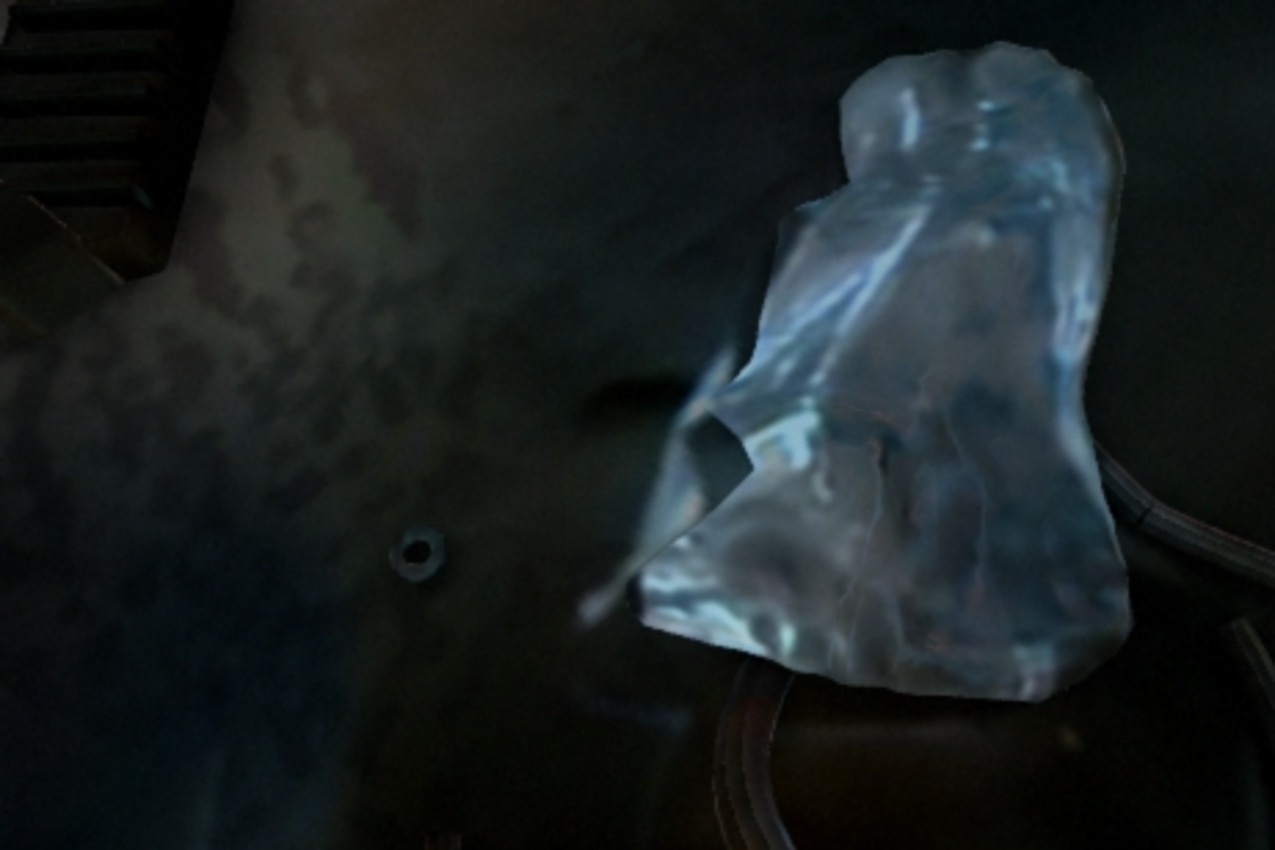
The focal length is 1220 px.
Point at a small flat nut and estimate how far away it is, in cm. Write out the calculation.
Pixel: (434, 542)
Edges: (418, 524), (418, 582)
Apparent size = 582 − 524 = 58 px
True size ≈ 1.7 cm
Distance = focal length × true size ÷ apparent size = 1220 × 1.7 ÷ 58 = 35.8 cm
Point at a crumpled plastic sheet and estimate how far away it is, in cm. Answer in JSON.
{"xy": [983, 550], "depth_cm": 31.0}
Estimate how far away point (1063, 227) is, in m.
0.31
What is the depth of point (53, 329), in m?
0.39
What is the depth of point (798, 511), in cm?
28.8
